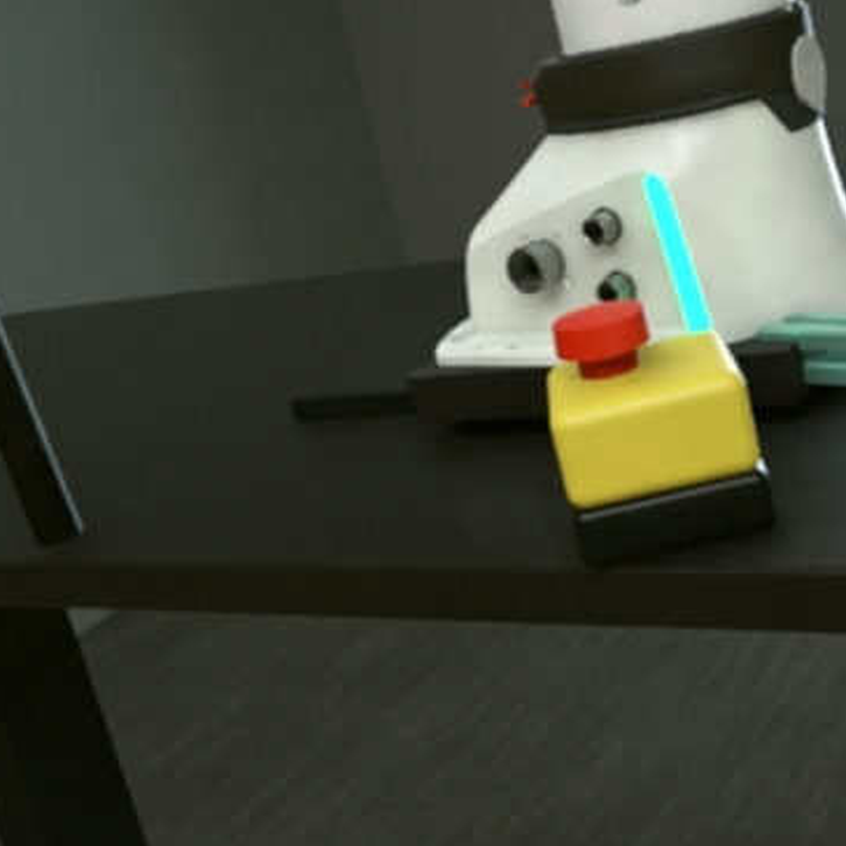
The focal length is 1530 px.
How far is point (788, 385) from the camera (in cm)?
65.7
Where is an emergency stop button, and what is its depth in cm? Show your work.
Location: (665, 436)
Opposite edges: (625, 300), (680, 547)
Size in pixels = √((680 − 625)² + (547 − 300)²) = 253 px
Actual size ≈ 9.4 cm
Distance from the camera = focal length × actual size ÷ size in pixels = 1530 × 9.4 ÷ 253 = 56.8 cm
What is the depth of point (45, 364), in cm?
121.2
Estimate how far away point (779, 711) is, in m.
2.127
